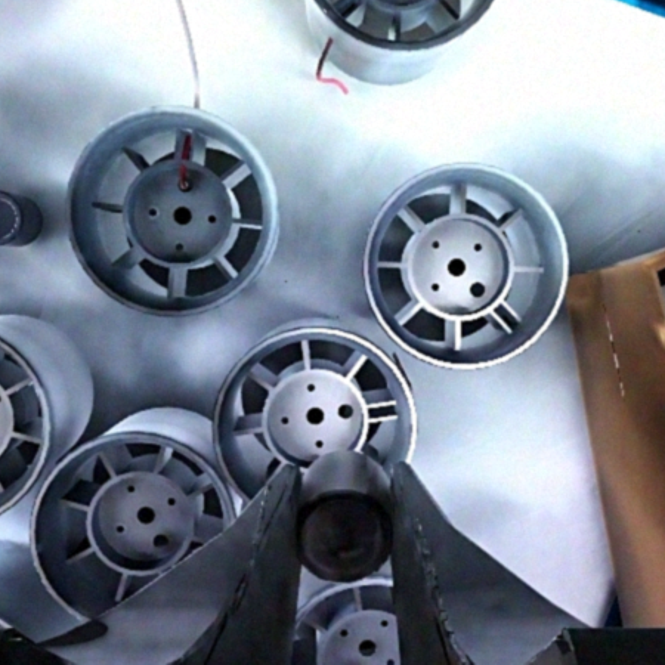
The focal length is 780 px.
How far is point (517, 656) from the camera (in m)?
0.06
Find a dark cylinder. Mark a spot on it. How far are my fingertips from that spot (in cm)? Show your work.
Where the fingertips would meet: pixel (343, 456), depth ≈ 14.4 cm
Dark cylinder: pixel (325, 523), depth ≈ 14.0 cm
Forward = object depth − fingertip depth = 14.0 − 14.4 = -0.4 cm
Right of the fingertips ≈ -0.3 cm
Down from the fingertips ≈ 1.1 cm
Distance = √(forward² + right² + down²) = √((-0.4)² + (-0.3)² + 1.1²) = 1.2 cm
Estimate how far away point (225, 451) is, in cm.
21.5
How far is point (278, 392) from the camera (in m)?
0.23
